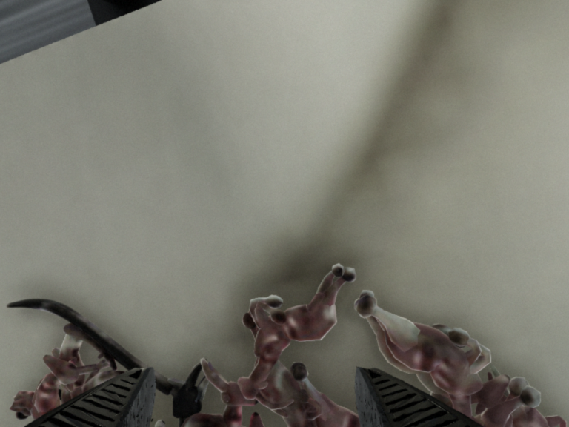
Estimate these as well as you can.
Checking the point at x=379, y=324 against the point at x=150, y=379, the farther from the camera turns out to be the point at x=379, y=324.
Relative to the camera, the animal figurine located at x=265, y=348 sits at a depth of 0.186 meters.
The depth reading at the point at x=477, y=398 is 0.177 meters.
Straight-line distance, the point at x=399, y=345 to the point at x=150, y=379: 0.075 meters.
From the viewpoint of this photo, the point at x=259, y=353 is 0.188 meters away.
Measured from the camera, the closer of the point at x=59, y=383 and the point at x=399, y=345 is the point at x=399, y=345.
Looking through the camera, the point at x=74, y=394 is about 0.198 meters away.
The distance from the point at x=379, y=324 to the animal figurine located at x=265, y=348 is 0.038 meters.
